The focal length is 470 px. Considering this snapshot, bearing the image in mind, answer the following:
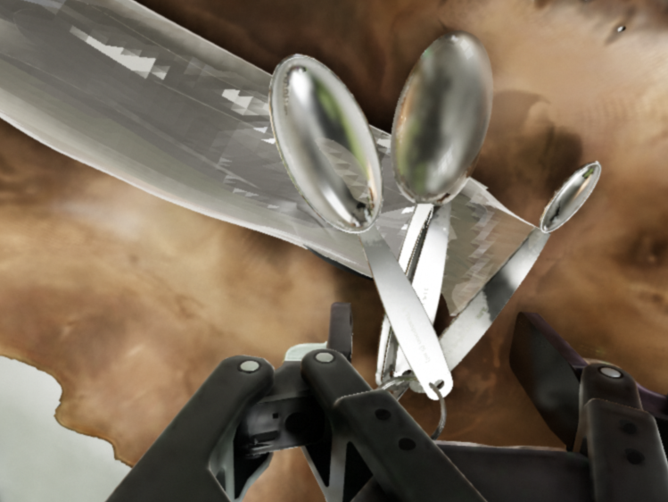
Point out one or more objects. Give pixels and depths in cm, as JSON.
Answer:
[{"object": "measuring spoons", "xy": [445, 121], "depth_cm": 12.0}]

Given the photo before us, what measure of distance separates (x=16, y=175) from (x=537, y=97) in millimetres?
151

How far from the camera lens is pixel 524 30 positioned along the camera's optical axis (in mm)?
115

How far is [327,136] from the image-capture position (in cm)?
13.8

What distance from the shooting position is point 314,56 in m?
0.147

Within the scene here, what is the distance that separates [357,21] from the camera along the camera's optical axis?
13.5cm

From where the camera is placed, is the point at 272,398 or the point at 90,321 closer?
the point at 272,398

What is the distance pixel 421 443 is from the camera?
0.083 m

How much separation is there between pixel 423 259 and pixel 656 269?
2.71 inches

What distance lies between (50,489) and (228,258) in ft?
0.599

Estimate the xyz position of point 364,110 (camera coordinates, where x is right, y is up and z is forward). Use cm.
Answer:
(1.0, 4.5, 15.1)

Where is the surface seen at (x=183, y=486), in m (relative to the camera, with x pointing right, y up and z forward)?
(-0.025, -0.039, 0.077)

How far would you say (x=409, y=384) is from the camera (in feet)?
0.607

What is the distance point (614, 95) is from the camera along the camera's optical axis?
0.126 meters

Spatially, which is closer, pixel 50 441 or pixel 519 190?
pixel 519 190

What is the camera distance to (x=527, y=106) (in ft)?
0.448
